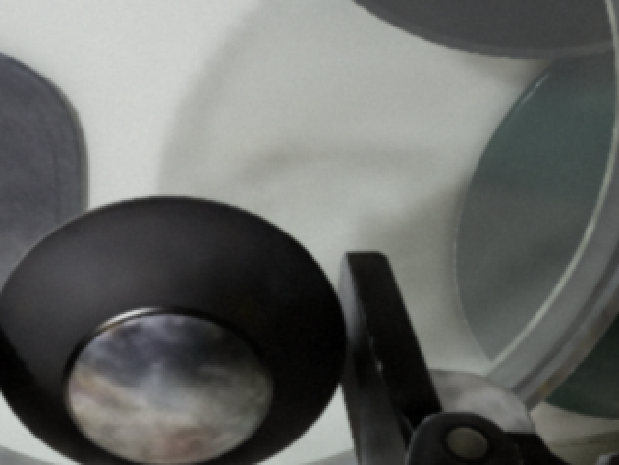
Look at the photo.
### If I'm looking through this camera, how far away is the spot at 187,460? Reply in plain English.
The estimated depth of the spot at 187,460 from the camera is 5.1 inches.

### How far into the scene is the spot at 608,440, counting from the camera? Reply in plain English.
In camera coordinates, the spot at 608,440 has a depth of 19.3 inches.

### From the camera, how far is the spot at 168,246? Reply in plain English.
From the viewpoint of this photo, the spot at 168,246 is 4.5 inches away.

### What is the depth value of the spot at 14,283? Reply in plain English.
Seen from the camera, the spot at 14,283 lies at a depth of 4.6 inches.

